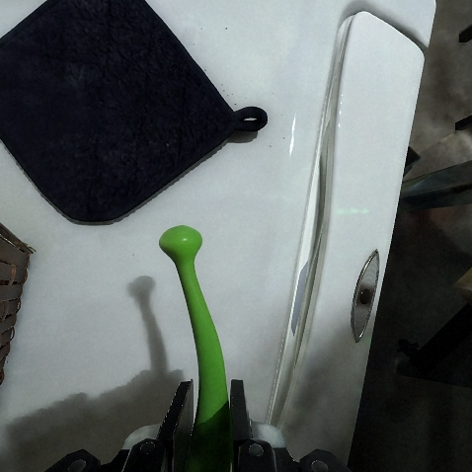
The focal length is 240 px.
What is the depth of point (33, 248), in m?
0.199
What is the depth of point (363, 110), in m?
0.227
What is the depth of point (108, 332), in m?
0.203
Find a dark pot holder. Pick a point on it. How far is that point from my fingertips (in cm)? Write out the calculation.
Where the fingertips would meet: at (211, 400), depth ≈ 11.9 cm
Dark pot holder: at (121, 86), depth ≈ 18.3 cm
Ahead = object depth − fingertip depth = 18.3 − 11.9 = 6.4 cm
Right of the fingertips ≈ -7.4 cm
Down from the fingertips ≈ -19.8 cm
Total distance = √(ahead² + right² + down²) = √(6.4² + (-7.4)² + (-19.8)²) = 22.1 cm
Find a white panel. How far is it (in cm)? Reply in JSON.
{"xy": [345, 320], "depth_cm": 24.4}
